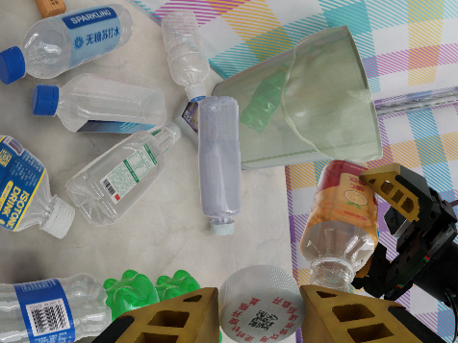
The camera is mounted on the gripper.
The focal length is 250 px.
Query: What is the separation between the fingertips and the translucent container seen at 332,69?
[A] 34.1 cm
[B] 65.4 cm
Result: A
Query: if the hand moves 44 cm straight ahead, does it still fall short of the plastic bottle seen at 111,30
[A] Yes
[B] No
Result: B
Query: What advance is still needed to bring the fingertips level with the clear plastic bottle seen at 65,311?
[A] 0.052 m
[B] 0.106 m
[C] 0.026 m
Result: C
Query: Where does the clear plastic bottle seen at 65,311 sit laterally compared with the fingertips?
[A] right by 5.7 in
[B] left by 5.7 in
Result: B
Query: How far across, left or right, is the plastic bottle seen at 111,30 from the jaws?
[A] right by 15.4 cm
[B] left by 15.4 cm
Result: B
